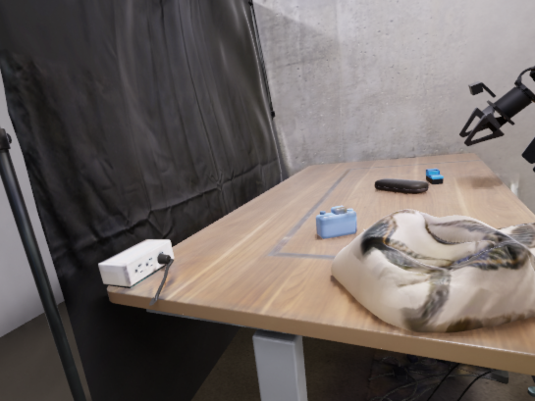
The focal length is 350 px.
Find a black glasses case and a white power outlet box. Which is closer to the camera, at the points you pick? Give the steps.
Black glasses case: at (413, 184), depth ≈ 97.0 cm
White power outlet box: at (143, 255), depth ≈ 66.1 cm
Depths: 66.1 < 97.0
Answer: white power outlet box
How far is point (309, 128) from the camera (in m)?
1.816
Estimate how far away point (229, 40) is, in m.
1.451
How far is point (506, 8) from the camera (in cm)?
132.1
